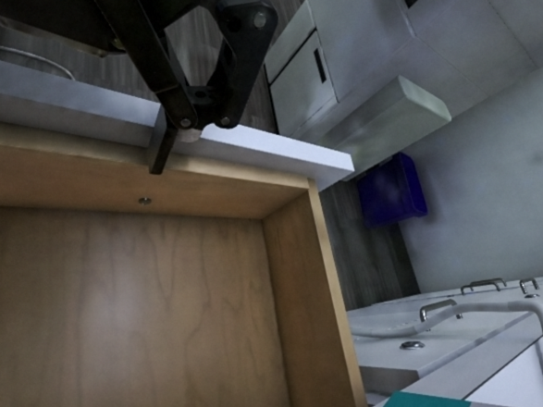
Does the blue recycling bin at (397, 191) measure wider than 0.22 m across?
yes
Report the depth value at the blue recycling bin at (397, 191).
approximately 1.49 m
